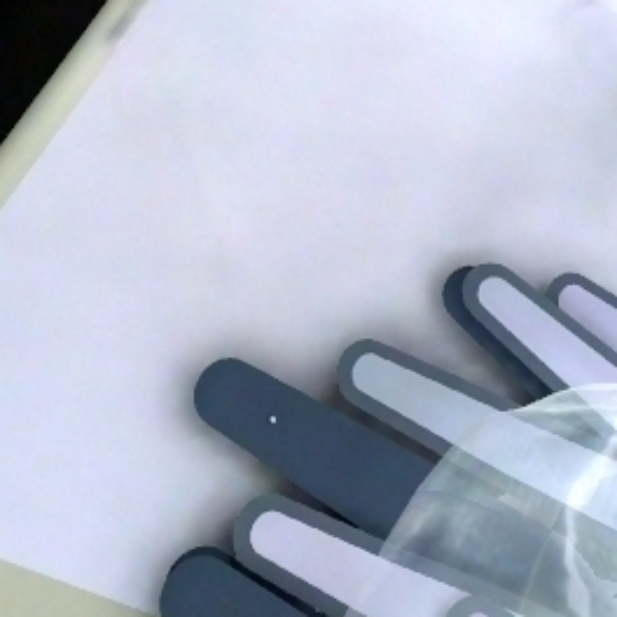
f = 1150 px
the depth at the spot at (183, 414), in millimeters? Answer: 494 mm
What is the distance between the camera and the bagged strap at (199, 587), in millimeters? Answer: 456 mm
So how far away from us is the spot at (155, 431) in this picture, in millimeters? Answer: 488 mm
